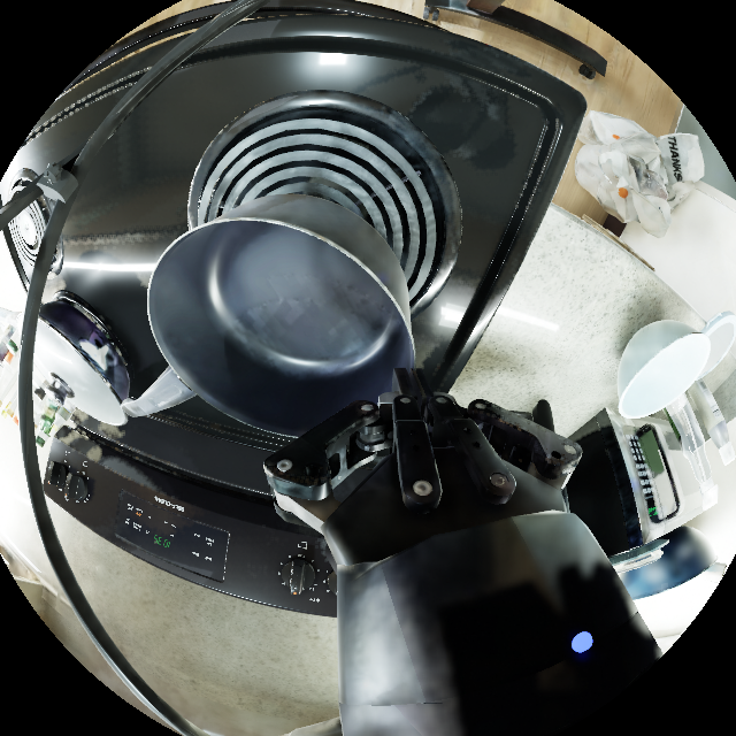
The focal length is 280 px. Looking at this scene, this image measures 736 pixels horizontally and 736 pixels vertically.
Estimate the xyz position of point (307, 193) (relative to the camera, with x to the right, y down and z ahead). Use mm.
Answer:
(-52, -150, 210)

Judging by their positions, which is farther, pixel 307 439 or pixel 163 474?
pixel 163 474

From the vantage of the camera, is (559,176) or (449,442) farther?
(559,176)

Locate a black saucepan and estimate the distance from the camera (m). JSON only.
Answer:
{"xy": [297, 339], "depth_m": 0.274}

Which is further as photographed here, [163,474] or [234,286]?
[163,474]

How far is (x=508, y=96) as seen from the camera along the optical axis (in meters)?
0.11

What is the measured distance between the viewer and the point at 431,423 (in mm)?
131

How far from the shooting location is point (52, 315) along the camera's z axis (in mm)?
203

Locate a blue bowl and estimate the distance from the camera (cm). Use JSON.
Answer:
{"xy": [667, 358], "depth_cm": 27.8}

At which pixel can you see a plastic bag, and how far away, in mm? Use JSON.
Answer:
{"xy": [610, 156], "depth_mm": 437}

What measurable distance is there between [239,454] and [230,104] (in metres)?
0.51

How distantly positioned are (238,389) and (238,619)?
19.36 inches

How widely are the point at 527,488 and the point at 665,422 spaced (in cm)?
79.1

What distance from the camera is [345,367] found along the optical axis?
0.929 ft

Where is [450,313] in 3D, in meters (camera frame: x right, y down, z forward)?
(0.076, -0.051, 0.253)

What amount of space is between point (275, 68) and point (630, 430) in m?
0.70

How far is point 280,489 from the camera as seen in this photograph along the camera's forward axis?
8.6 cm

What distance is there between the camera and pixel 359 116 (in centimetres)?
14.0

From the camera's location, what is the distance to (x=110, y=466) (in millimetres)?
360

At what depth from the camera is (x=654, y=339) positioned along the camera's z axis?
22.4 centimetres
